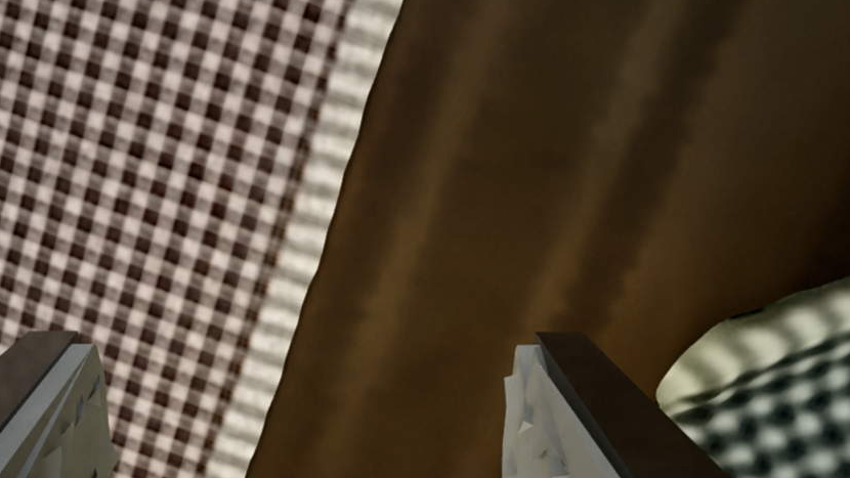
lateral delta fingertips to the spot at [649, 8]
Answer: Around 3 inches right.
Quick one: fingertip distance to the spot at [780, 140]?
Answer: About 7 inches straight-line.
Along the gripper's forward direction, how far do the fingertips have left to the spot at [649, 8]?
Answer: 6 inches from the fingertips.
